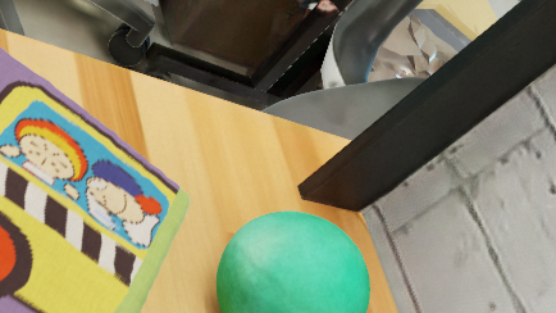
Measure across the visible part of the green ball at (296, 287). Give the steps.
Physical size ≈ 6.1 cm
Endpoints: (216, 287), (369, 287)
Size in pixels = 369 − 216 = 153 px
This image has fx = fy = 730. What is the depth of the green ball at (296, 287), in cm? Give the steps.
Distance from the camera = focal length × physical size / size in pixels = 730 × 6.1 / 153 = 29.1 cm
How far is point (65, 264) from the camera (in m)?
0.17
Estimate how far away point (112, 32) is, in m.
1.32
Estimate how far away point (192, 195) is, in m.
0.34
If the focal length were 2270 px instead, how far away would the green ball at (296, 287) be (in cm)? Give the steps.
Distance from the camera = focal length × physical size / size in pixels = 2270 × 6.1 / 153 = 90.5 cm
